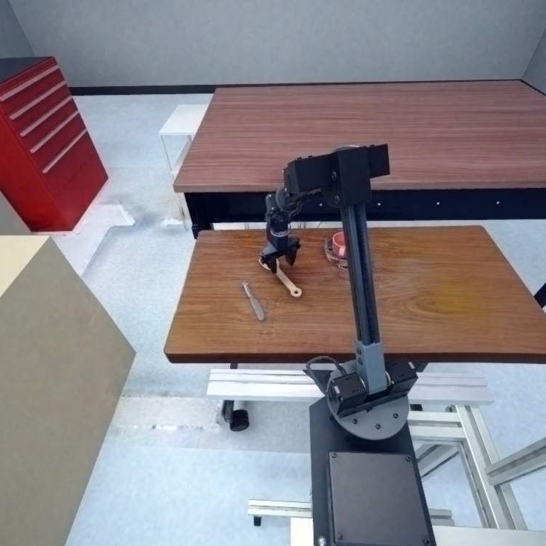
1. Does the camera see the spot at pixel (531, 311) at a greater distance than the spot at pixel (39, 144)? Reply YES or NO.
NO
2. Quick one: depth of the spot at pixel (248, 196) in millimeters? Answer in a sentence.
It's roughly 1020 millimetres from the lens.
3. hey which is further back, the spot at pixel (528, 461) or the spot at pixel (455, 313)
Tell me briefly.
The spot at pixel (455, 313).
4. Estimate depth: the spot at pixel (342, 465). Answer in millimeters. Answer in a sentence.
It's roughly 381 millimetres from the lens.
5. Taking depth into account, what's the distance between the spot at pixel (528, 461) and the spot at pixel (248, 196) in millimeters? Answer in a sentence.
It's about 889 millimetres.
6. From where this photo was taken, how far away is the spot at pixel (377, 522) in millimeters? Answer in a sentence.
The camera is 341 millimetres from the spot at pixel (377, 522).
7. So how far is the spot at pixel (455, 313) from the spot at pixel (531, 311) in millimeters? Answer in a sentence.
I get 161 millimetres.
